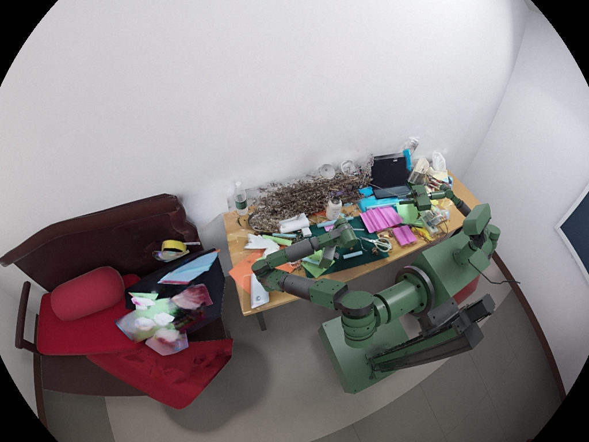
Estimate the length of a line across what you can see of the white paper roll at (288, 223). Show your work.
Actual size ≈ 15.8 cm
Endpoints: (278, 226), (307, 219)
Apparent size = sqrt((307 - 278)^2 + (226 - 219)^2) = 30 px
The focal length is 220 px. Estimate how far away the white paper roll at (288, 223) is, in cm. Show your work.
Depth = focal length * actual size / apparent size = 220 * 15.8 / 30 = 115.9 cm
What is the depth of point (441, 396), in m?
1.091
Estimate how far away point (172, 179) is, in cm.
93.6
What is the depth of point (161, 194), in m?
0.955
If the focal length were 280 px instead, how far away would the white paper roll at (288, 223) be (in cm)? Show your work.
Depth = focal length * actual size / apparent size = 280 * 15.8 / 30 = 147.5 cm
